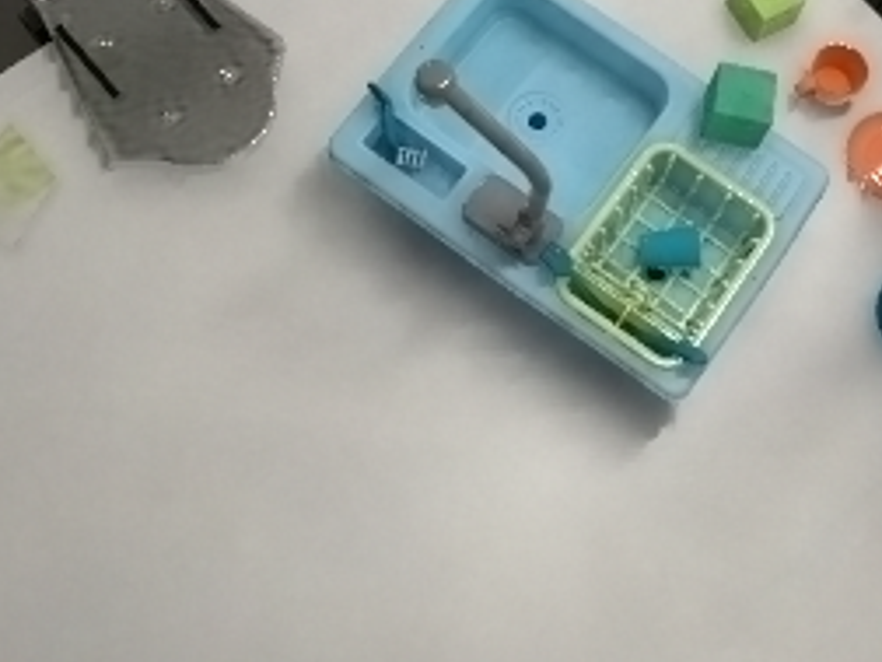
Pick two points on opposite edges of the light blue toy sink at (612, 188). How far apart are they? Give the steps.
Physical size: about 38.9 cm
Edges: (408, 45), (759, 292)
Size in pixels = sqrt((759 - 408)^2 + (292 - 45)^2) = 429 px
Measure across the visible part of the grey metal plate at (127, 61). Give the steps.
Physical size: about 16.4 cm
Edges: (80, 94), (230, 0)
Size in pixels = sqrt((230 - 80)^2 + (94 - 0)^2) = 177 px
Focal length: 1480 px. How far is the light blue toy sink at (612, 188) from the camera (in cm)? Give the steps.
Depth = focal length * physical size / size in pixels = 1480 * 38.9 / 429 = 134.2 cm
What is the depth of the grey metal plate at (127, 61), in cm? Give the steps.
Depth = focal length * physical size / size in pixels = 1480 * 16.4 / 177 = 137.1 cm
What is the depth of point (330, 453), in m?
1.299
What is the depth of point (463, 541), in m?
1.288
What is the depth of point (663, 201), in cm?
139.2
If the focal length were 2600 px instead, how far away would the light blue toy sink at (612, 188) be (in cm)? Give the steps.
Depth = focal length * physical size / size in pixels = 2600 * 38.9 / 429 = 235.8 cm
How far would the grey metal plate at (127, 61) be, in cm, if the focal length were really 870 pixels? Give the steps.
Depth = focal length * physical size / size in pixels = 870 * 16.4 / 177 = 80.6 cm
